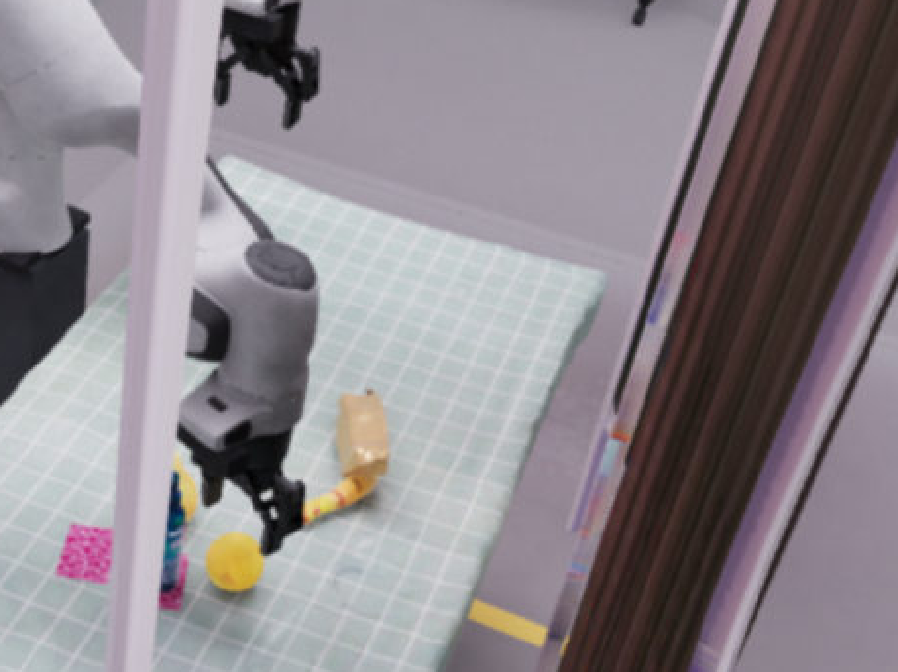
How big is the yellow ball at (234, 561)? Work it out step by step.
Physical span ≈ 6.2 cm
Endpoints: (214, 582), (255, 541)
Span in pixels = √((255 - 214)² + (582 - 541)²) = 58 px
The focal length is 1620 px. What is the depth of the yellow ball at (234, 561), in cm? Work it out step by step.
Depth = focal length × physical span / span in pixels = 1620 × 6.2 / 58 = 173.2 cm
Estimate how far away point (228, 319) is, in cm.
151.0
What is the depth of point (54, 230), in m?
2.210
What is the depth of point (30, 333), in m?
2.252
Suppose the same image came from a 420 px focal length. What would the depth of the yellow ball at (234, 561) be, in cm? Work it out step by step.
Depth = focal length × physical span / span in pixels = 420 × 6.2 / 58 = 44.9 cm
